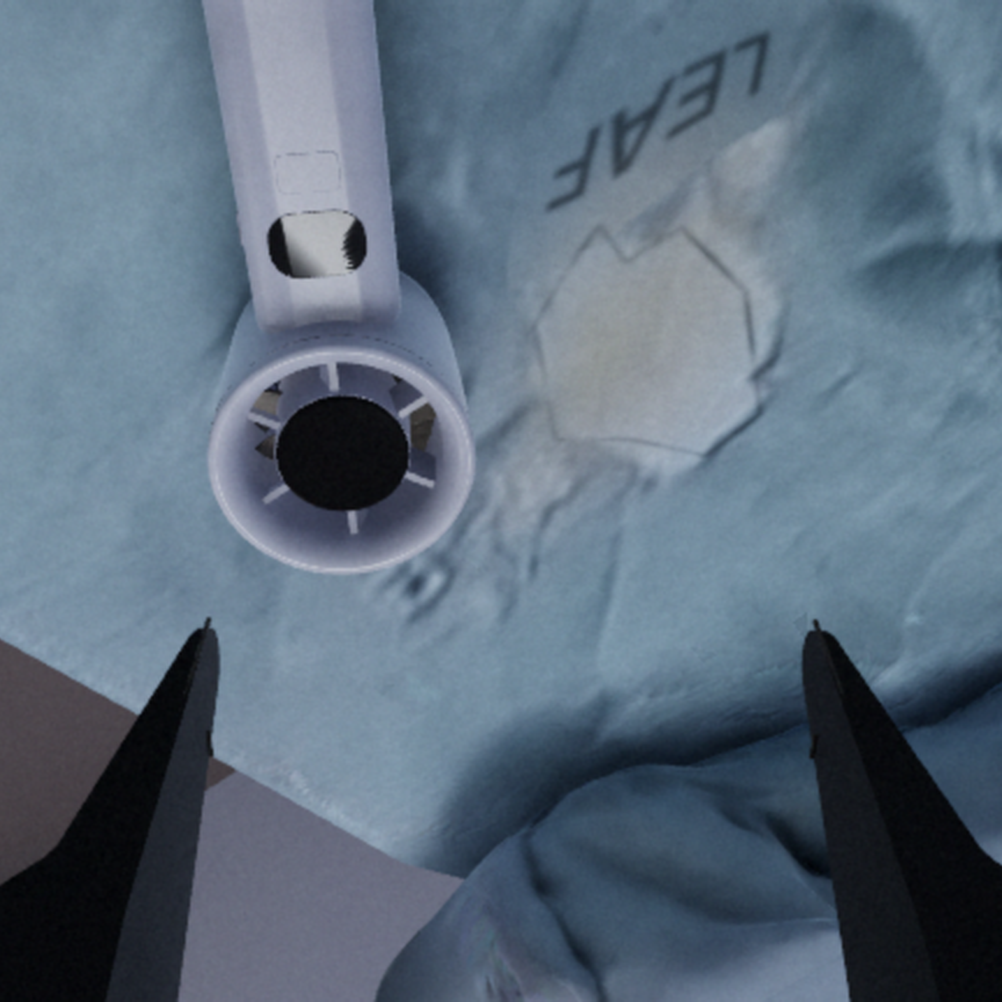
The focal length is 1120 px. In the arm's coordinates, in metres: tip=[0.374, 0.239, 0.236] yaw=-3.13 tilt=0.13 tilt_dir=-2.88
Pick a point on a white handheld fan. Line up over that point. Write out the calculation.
White handheld fan: pixel (367, 397)
Going straight down, the gripper lands at: (392, 42)
Gap right in the picture: about -0.011 m
Gap up in the picture: about -0.054 m
Picture right, in the arm's axes = (cos(yaw), sin(yaw)) = (cos(-3.13), sin(-3.13)) = (-1.000, -0.012)
Picture up, in the arm's axes = (-sin(yaw), cos(yaw)) = (0.012, -1.000)
Move = gap right * picture right + gap up * picture up = -0.011 * (-1.000, -0.012) + (-0.054) * (0.012, -1.000) = (0.010, 0.054) m
Target = tip + move = (0.374, 0.239) + (0.010, 0.054) = (0.384, 0.293) m
Distance to move = sqrt(0.010^2 + 0.054^2) = 0.055 m
Already lined up (within 0.02 m)? 0.055 >= 0.02, so no
